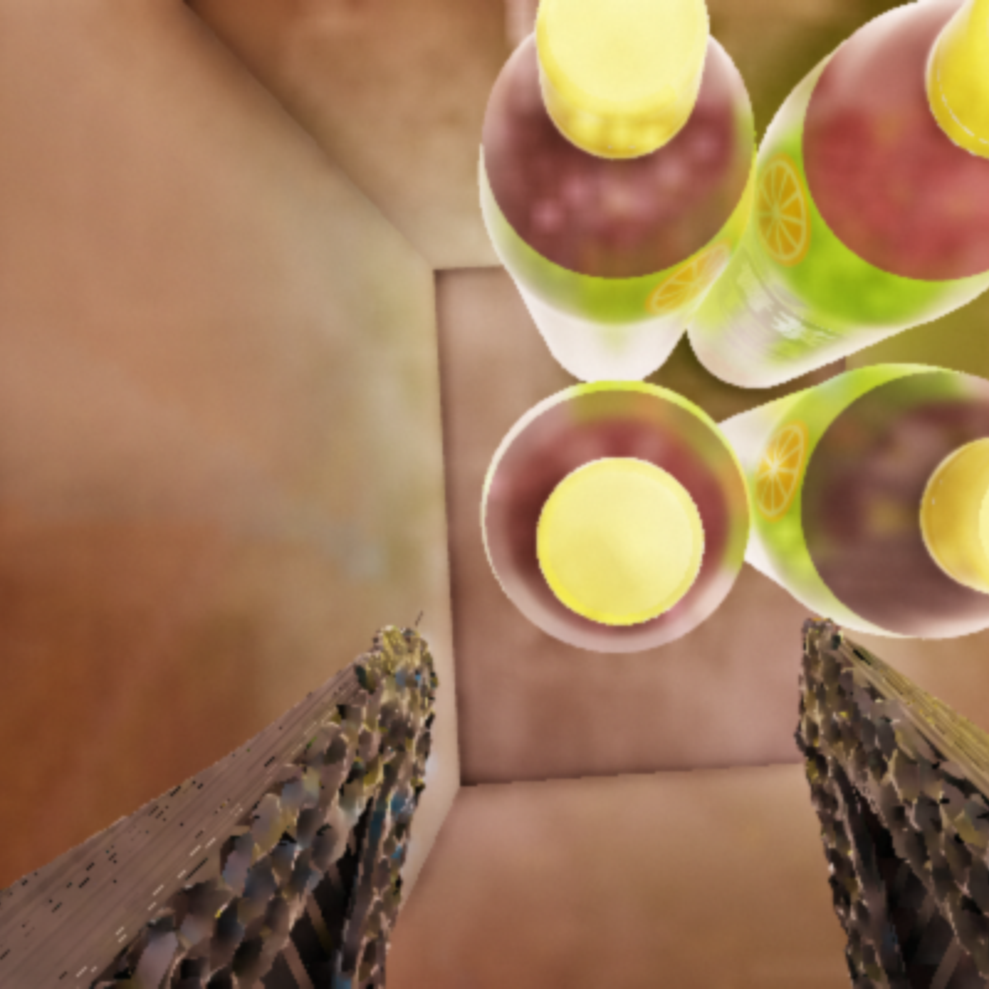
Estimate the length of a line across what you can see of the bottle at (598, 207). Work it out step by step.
Real span: about 6.7 cm
Edge pixels: (482, 206), (751, 210)
Span in pixels = sqrt((751 - 482)^2 + (210 - 206)^2) = 269 px
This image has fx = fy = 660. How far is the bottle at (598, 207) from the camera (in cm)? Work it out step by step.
Distance from the camera = focal length * real span / span in pixels = 660 * 6.7 / 269 = 16.4 cm
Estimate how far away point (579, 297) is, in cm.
17.1
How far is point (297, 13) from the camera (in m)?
0.158
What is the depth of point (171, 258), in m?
0.143
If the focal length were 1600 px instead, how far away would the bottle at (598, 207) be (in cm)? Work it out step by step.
Distance from the camera = focal length * real span / span in pixels = 1600 * 6.7 / 269 = 39.9 cm
